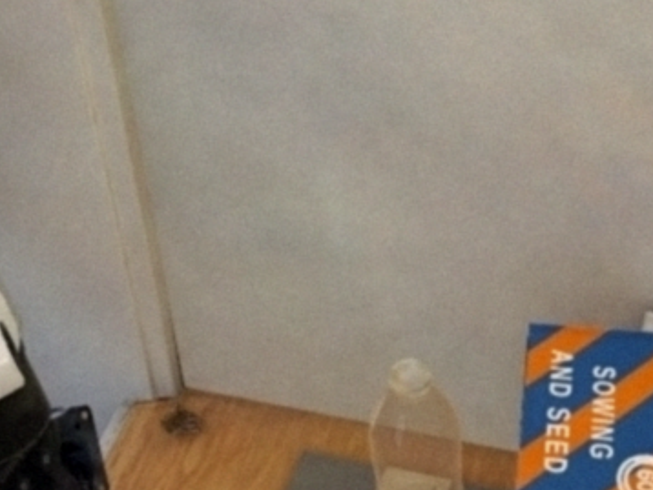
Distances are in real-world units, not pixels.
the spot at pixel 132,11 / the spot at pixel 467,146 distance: 24.5cm.
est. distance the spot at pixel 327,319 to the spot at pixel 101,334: 20.1cm.
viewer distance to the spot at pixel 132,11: 94.6cm.
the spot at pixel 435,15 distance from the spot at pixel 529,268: 21.9cm.
